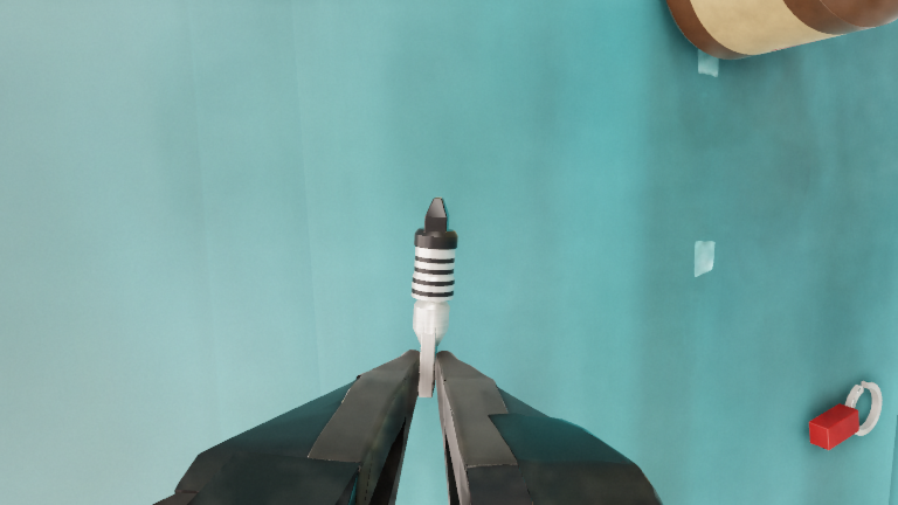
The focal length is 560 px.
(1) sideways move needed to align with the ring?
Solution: 8.6 in right, more or less.
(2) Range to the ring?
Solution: I'd say 11.9 in.
